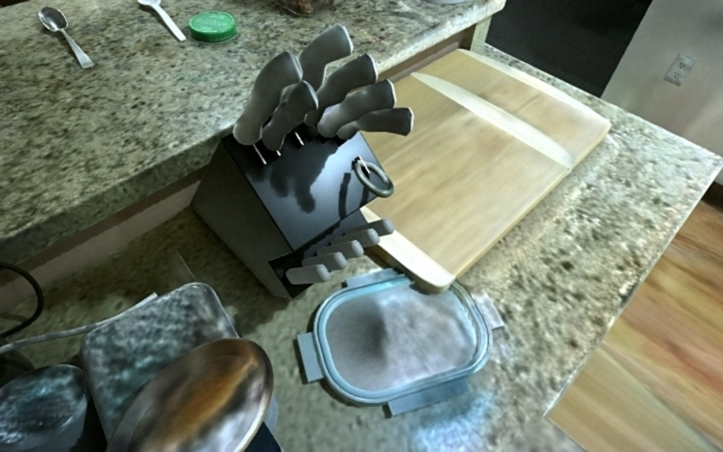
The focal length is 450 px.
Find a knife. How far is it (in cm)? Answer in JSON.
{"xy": [289, 119], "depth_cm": 35.1}
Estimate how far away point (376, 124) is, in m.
0.356
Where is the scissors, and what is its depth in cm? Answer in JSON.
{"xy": [360, 167], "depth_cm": 42.6}
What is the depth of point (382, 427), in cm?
44.6
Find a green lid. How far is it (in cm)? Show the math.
Position in the image: (214, 34)
Opposite edges: (189, 27), (236, 27)
Size in pixels = 236 - 189 = 47 px
Actual size: about 6.9 cm
Depth = focal length * actual size / size in pixels = 450 * 6.9 / 47 = 66.1 cm
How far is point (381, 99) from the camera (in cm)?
33.2
